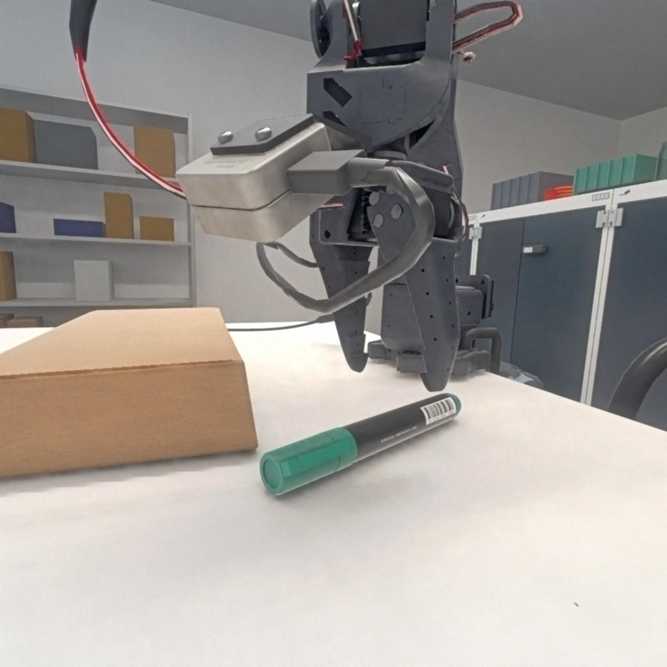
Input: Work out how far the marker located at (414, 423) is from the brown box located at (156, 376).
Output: roughly 0.126 m
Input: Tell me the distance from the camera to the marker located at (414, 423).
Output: roughly 0.209 m
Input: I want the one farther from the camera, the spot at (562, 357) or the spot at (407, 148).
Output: the spot at (562, 357)
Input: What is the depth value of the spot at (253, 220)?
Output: roughly 0.128 m
